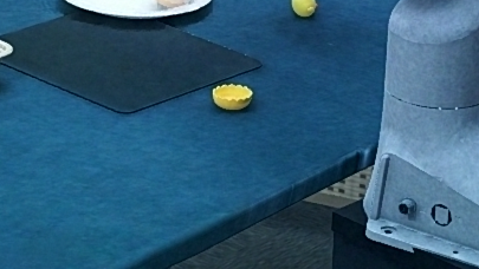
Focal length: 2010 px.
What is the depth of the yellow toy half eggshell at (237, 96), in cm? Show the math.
Physical size ≈ 4.5 cm
Edge pixels: (213, 96), (251, 96)
Apparent size = 251 − 213 = 38 px
Distance = focal length × physical size ÷ apparent size = 2010 × 4.5 ÷ 38 = 238.0 cm
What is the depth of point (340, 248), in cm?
211.0
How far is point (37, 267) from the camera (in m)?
1.989
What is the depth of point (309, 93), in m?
2.438
